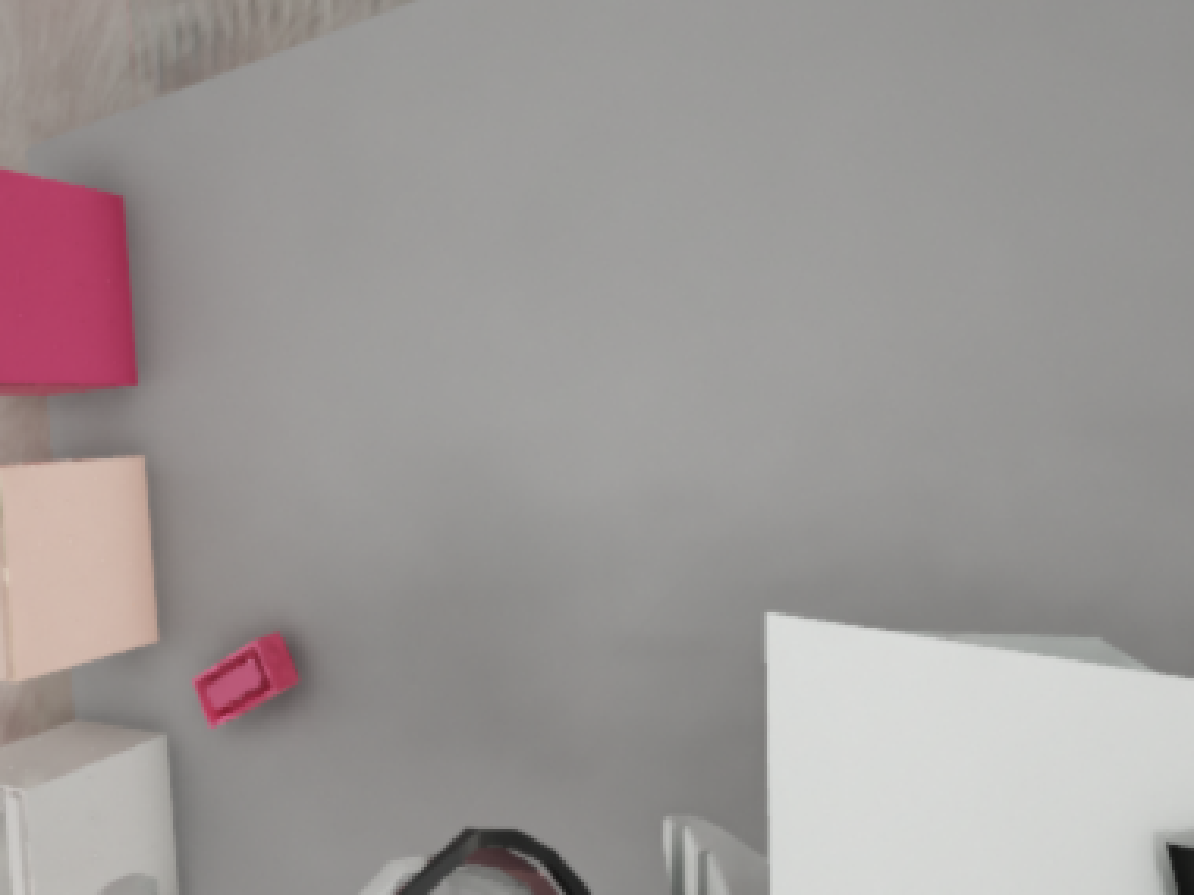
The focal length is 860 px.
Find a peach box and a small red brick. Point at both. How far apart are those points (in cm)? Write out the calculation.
Peach box: at (14, 591), depth ≈ 24.6 cm
Small red brick: at (262, 657), depth ≈ 24.7 cm
Gap in the image plane ≈ 7.3 cm
Depth gap = 24.7 - 24.6 = 0.1 cm
Total distance = sqrt(gap in the image plane^2 + depth gap^2) = sqrt(7.3^2 + 0.1^2) = 7.3 cm
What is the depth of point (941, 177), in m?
0.167
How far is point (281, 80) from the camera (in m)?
0.247
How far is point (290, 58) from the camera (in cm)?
24.5
